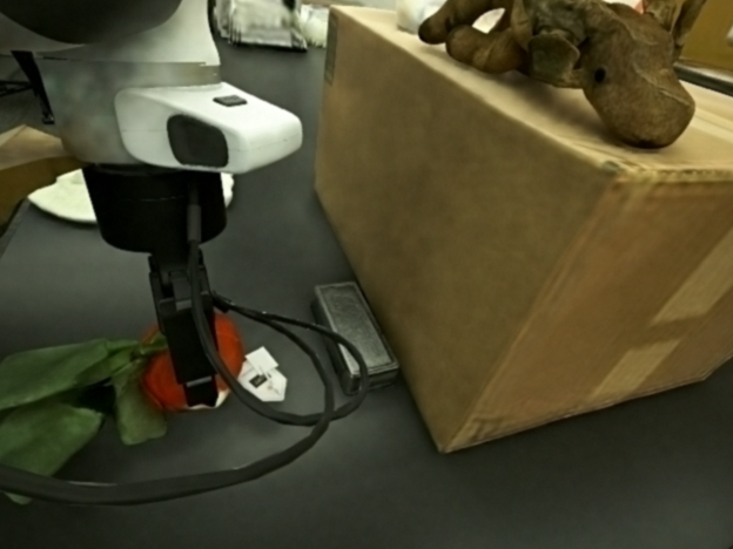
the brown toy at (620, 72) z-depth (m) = 0.193
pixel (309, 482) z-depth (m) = 0.304
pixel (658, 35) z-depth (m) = 0.189
